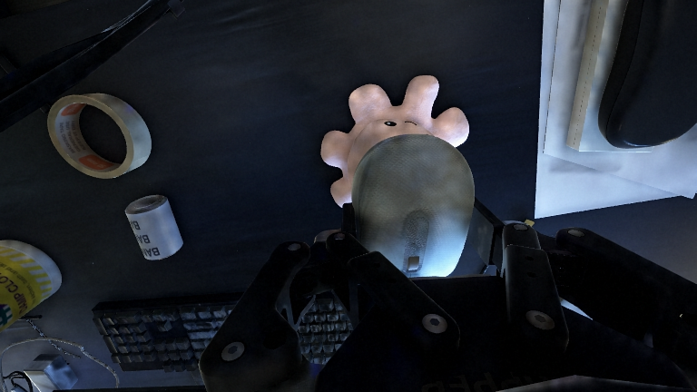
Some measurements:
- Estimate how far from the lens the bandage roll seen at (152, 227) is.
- 352 millimetres
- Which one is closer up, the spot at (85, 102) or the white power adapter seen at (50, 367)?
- the spot at (85, 102)
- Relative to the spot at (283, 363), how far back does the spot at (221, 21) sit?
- 227 millimetres
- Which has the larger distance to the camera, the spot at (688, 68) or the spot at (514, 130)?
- the spot at (514, 130)
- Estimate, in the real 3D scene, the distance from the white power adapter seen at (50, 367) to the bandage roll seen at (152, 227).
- 413 millimetres
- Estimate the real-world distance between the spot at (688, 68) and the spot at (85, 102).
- 569 millimetres
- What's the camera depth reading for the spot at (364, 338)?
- 74 millimetres
